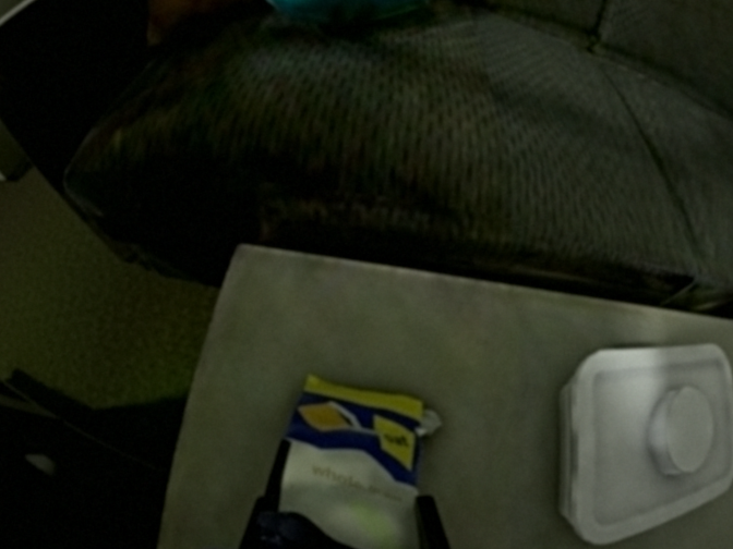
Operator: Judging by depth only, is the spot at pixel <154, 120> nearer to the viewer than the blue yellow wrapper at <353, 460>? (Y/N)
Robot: N
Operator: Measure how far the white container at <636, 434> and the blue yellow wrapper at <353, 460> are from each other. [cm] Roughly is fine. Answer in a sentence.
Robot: That's roughly 15 cm.
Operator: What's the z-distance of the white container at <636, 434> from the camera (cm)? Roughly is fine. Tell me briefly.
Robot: About 14 cm from the camera.
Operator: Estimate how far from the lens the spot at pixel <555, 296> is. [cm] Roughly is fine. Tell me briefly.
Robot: About 21 cm from the camera.
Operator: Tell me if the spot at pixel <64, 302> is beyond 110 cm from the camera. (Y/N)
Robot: N
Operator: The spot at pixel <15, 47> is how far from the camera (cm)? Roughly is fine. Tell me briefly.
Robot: 18 cm, roughly.
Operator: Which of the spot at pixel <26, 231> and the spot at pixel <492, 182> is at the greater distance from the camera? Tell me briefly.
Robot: Looks like the spot at pixel <26, 231>.
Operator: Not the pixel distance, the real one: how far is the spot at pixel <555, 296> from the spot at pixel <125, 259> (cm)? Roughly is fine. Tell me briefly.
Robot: Somewhere around 72 cm.
